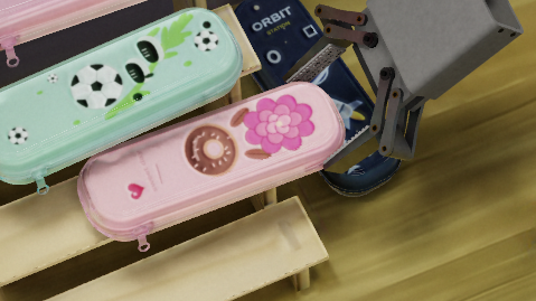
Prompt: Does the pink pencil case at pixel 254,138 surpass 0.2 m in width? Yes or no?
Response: no

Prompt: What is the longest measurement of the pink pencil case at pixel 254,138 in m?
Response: 0.22 m

